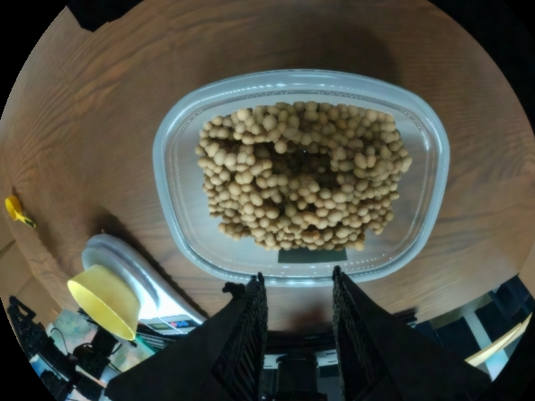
Is the white kitchen scale at (118,258) left or right of the robot hand?
Left.
Find the gripper displacement, left-right and up-down in the camera view, that aligns it with the clear plastic container at (190,111).
Left: 50 mm; up: 81 mm.
Give the sideways, vertical and forward/back distances from the fingertips to the yellow bowl at (113,305).
Left: 204 mm; down: 92 mm; forward: 25 mm.
I want to know the distance between the gripper fingertips and pixel (491,258).
368 mm.
